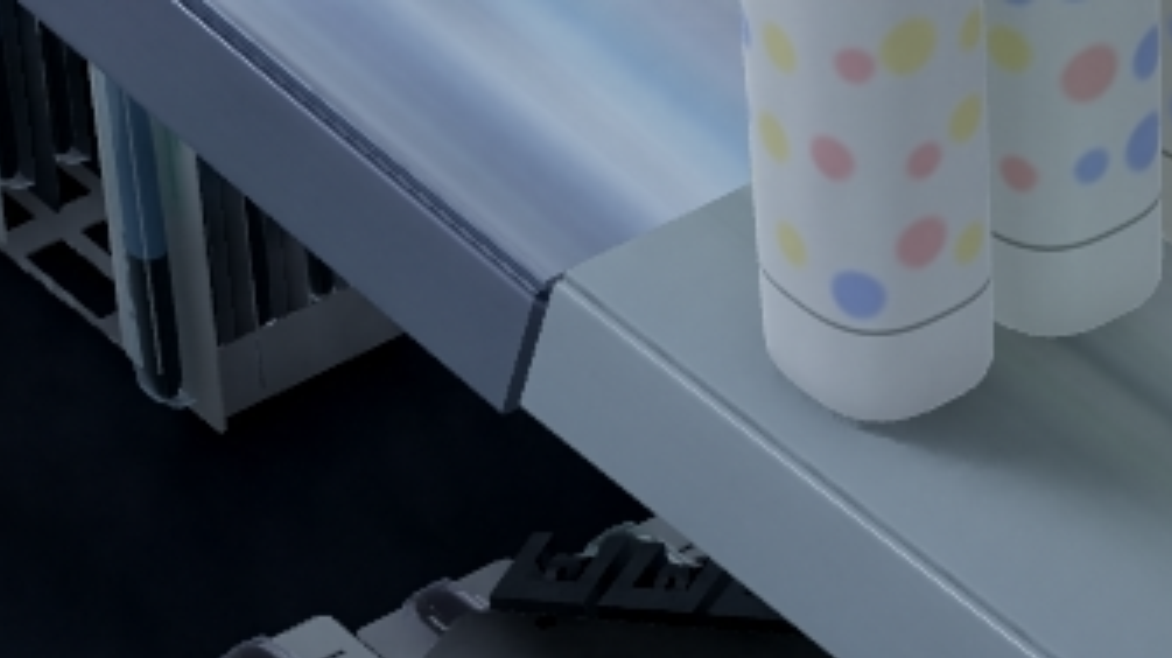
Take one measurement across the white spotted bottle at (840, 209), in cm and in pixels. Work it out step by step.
True size ≈ 5.0 cm
Edge pixels: (756, 212), (989, 204)
Size in the image = √((989 − 756)² + (212 − 204)²) = 233 px
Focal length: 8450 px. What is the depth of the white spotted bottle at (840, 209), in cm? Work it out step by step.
Depth = focal length × true size / size in the image = 8450 × 5.0 / 233 = 181.3 cm
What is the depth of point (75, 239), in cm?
245.3
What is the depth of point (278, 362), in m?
2.387
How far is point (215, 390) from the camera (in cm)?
237.2
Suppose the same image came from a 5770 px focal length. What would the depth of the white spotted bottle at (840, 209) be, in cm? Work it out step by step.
Depth = focal length × true size / size in the image = 5770 × 5.0 / 233 = 123.8 cm
